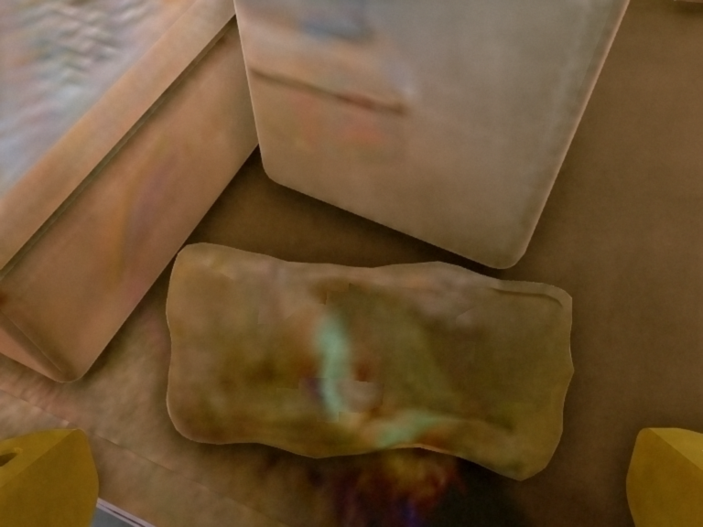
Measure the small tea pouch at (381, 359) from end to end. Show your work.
Real size ≈ 6.4 cm
Endpoints: (171, 336), (570, 381)
Size in pixels = √((570 - 171)² + (381 - 336)²) = 402 px
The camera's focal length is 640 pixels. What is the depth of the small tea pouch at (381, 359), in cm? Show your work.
Distance from the camera = focal length · real size / size in pixels = 640 · 6.4 / 402 = 10.2 cm
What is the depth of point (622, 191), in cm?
13.8
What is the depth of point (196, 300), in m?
0.10
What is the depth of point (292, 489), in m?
0.11
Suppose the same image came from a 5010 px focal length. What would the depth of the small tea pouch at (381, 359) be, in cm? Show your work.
Distance from the camera = focal length · real size / size in pixels = 5010 · 6.4 / 402 = 79.8 cm
